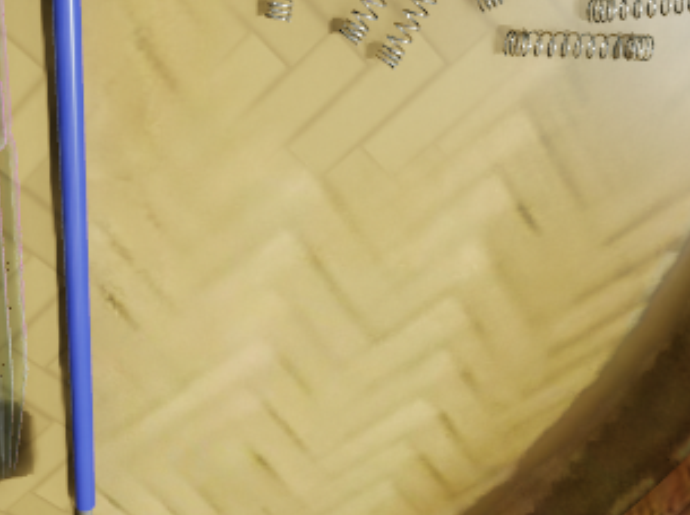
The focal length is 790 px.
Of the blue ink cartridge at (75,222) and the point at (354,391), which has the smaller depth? The blue ink cartridge at (75,222)
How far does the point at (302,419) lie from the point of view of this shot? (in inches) 4.8in
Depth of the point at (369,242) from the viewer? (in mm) 109mm
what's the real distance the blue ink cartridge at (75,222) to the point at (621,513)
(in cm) 9.5cm
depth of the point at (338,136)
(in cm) 10.1cm
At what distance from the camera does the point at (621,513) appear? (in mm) 131mm
